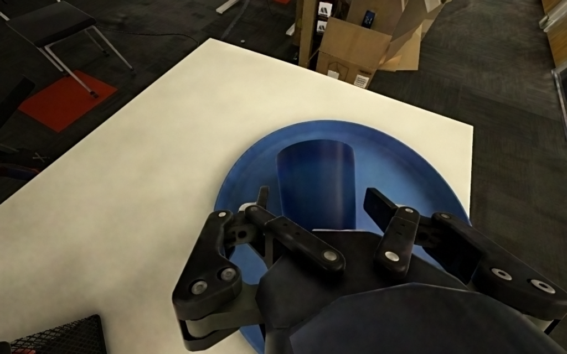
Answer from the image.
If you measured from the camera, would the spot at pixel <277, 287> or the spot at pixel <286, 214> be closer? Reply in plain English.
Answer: The spot at pixel <277, 287> is nearer the lens.
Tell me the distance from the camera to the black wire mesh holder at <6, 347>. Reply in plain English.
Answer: Roughly 10cm from the viewpoint.
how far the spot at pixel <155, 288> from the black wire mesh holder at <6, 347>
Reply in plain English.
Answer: Around 7cm.
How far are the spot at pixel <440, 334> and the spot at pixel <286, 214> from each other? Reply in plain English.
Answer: Around 12cm.
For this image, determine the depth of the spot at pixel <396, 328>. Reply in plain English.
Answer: Estimated at 3cm.
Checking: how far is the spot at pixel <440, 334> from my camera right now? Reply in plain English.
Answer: The spot at pixel <440, 334> sits about 3cm away.
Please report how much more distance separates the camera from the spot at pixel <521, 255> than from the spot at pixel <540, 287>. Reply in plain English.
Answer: 111cm farther.
